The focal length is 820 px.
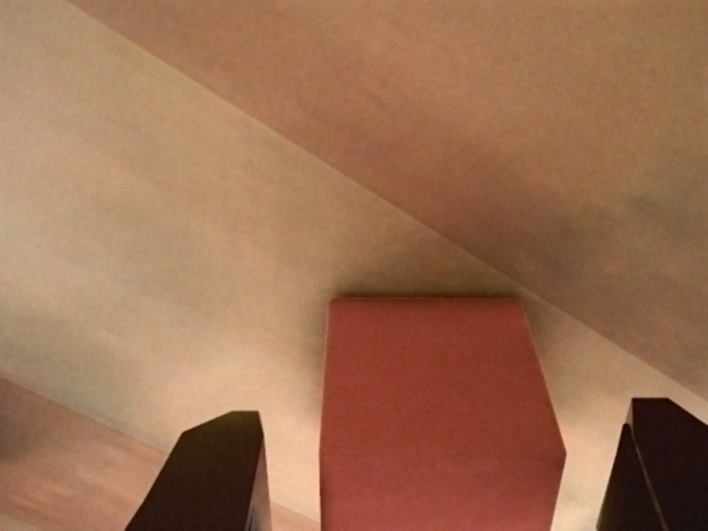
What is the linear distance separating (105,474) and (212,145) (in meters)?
0.066

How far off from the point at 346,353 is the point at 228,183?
0.090 ft

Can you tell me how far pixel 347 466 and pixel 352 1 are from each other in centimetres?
5.4

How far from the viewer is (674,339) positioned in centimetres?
12.3

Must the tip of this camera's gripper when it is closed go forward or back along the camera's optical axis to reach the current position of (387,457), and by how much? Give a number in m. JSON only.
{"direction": "back", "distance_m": 0.019}

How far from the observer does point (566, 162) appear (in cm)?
10.7

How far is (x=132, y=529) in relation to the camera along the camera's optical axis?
0.284 feet

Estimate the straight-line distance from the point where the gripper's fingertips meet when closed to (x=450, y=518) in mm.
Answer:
15

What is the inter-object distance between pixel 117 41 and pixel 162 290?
0.120ft

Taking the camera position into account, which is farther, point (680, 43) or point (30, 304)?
point (30, 304)

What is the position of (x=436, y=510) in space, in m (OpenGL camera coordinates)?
(0.010, -0.029, -0.097)

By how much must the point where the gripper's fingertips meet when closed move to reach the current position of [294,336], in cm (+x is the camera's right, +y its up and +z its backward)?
(-2.0, 1.5, -1.1)

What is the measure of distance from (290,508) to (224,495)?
5.5cm

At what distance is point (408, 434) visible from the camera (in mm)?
95

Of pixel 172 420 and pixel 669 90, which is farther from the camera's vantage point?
pixel 172 420

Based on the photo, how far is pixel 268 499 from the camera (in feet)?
0.349

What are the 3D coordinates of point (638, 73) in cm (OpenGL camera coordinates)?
(3.5, 2.3, -10.0)

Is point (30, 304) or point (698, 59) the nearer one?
point (698, 59)

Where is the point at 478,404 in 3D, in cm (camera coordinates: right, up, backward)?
(1.5, -1.7, -9.9)

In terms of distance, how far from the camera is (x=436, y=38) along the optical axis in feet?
0.320

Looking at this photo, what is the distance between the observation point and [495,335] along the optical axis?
0.361 ft

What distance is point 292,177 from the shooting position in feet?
0.354

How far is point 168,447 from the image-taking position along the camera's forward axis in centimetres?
13.6

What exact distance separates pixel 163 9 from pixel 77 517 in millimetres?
94

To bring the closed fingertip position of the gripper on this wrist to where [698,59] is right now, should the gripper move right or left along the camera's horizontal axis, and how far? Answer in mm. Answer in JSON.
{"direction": "right", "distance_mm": 31}
